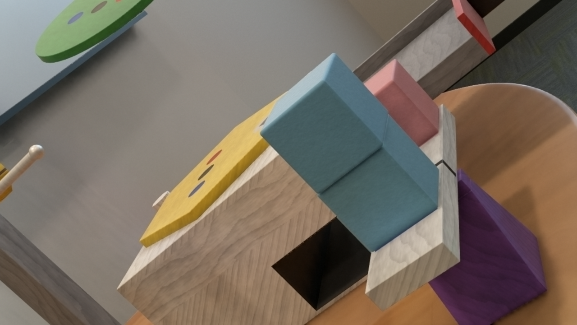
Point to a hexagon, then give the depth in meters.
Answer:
(219, 171), 0.453 meters

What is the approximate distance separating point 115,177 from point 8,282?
0.872 m

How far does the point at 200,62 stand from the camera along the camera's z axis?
1703 millimetres

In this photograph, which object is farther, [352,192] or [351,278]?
[351,278]

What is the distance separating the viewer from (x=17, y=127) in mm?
1082

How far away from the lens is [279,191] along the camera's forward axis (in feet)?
1.343

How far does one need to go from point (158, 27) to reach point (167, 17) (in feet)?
0.259

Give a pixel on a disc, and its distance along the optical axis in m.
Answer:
(73, 20), 0.564 m

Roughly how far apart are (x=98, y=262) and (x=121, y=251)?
5.6 cm

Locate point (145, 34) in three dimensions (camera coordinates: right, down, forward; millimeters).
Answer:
(-283, -253, 1578)

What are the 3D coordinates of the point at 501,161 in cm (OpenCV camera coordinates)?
(11.1, 0.0, 41.2)

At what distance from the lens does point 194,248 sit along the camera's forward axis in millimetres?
430

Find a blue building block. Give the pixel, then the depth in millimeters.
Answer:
[318,109], 259 millimeters

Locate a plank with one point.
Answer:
(437, 229)

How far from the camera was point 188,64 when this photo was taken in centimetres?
164.5

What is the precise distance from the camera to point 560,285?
29.2 cm

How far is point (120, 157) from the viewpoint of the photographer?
1229 mm

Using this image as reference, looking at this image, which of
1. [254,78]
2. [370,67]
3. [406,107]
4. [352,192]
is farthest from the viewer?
[254,78]

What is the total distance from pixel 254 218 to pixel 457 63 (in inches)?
5.14

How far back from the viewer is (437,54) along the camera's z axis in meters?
0.432

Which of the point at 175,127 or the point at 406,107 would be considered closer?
the point at 406,107
